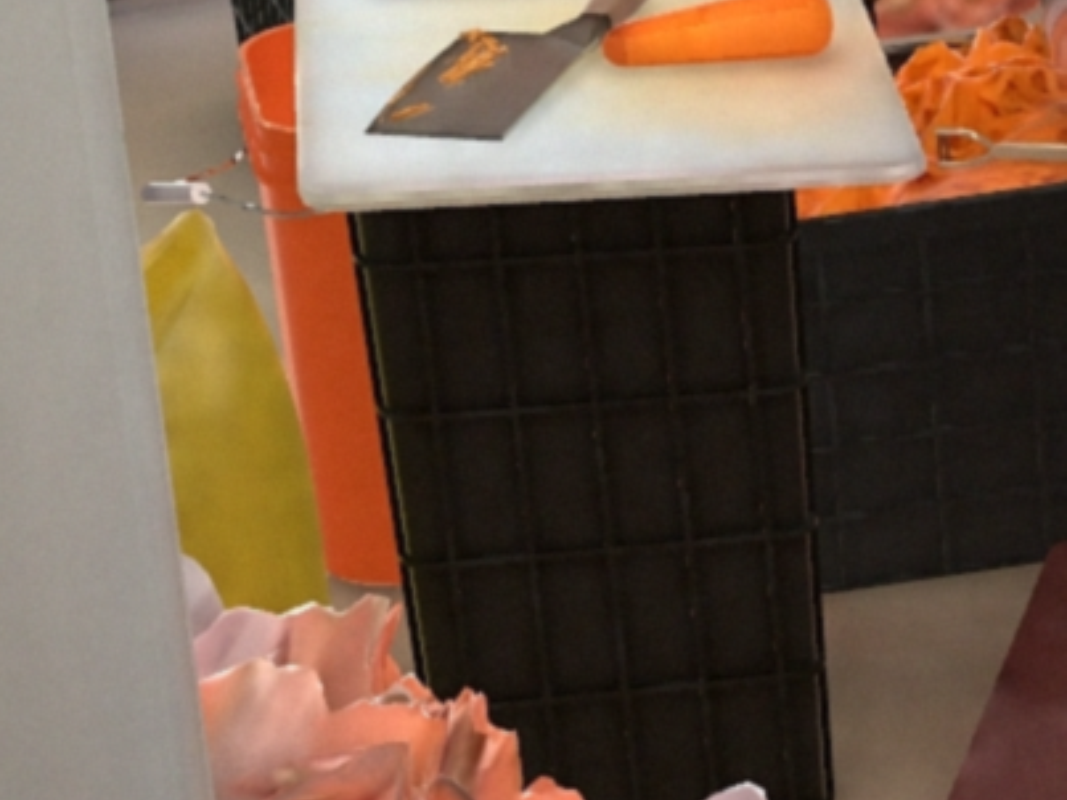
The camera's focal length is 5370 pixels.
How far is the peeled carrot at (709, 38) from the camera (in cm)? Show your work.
Actual span ~ 13.9 cm
Edges: (606, 59), (830, 14)
Span in pixels = sqrt((830 - 606)**2 + (59 - 14)**2) = 228 px
Distance = focal length * actual span / span in pixels = 5370 * 13.9 / 228 = 327.4 cm
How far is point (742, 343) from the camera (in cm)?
319.6
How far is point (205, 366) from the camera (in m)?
3.16
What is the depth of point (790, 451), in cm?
322.3
